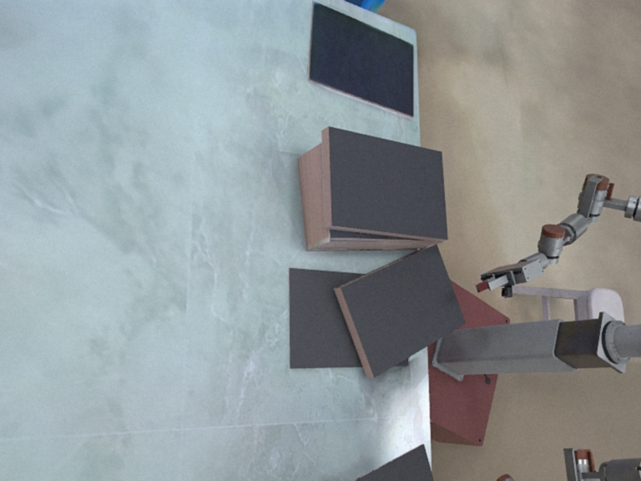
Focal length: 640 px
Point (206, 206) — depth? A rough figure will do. Point (206, 206) sits about 1.5 m away.
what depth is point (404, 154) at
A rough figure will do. 1.7 m or so.
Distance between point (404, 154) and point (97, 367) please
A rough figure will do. Roughly 0.9 m.
